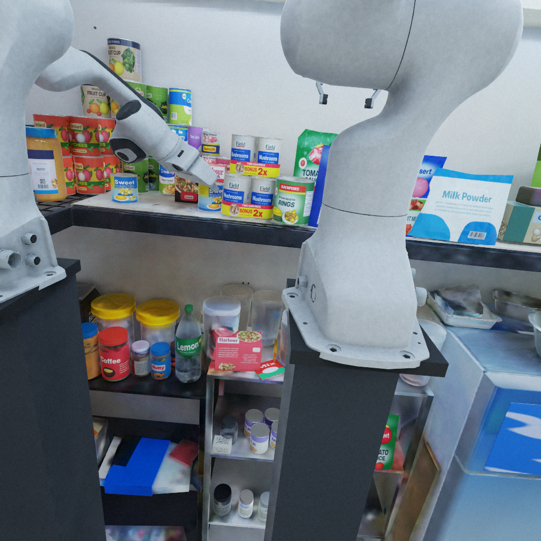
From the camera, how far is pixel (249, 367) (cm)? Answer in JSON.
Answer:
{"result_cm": 126}
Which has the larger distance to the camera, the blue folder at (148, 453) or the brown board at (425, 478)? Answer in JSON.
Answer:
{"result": "blue folder"}
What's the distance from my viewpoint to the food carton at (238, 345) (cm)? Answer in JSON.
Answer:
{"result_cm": 123}
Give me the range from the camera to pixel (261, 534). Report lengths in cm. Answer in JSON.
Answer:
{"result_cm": 181}
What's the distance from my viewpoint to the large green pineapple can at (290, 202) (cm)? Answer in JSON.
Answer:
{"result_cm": 95}
